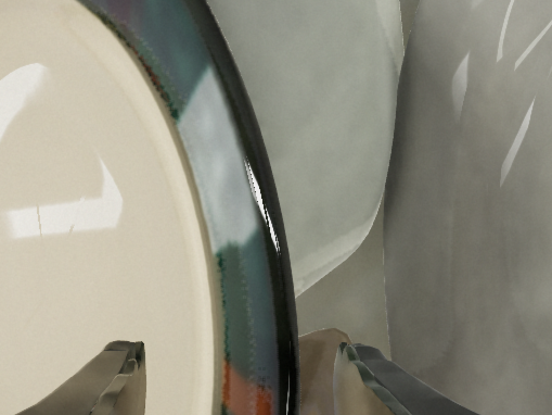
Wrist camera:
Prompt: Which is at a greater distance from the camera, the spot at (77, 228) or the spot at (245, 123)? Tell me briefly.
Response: The spot at (77, 228), it's more distant.

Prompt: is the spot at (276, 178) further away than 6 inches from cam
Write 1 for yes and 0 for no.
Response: 1

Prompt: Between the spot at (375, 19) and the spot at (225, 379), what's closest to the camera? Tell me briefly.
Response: The spot at (225, 379) sits closer.

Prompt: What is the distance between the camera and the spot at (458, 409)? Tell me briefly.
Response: Roughly 3.8 inches.

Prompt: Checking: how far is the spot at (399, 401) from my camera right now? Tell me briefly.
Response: 4.0 inches from the camera.

